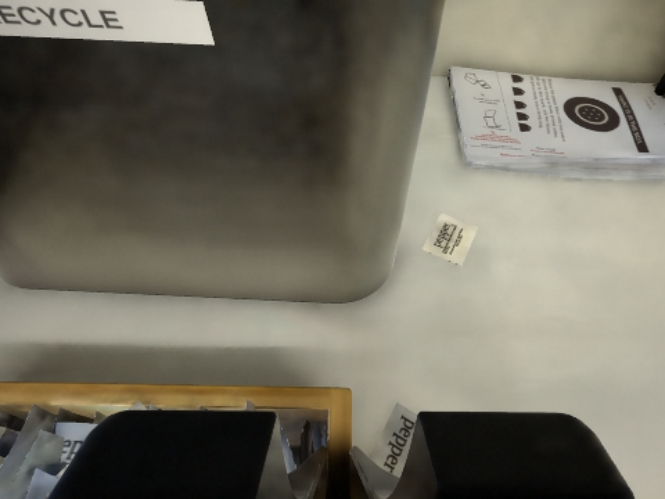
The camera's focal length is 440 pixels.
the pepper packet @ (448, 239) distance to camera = 27.8 centimeters
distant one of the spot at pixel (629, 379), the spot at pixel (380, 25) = The spot at pixel (629, 379)
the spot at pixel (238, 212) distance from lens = 19.2 centimeters
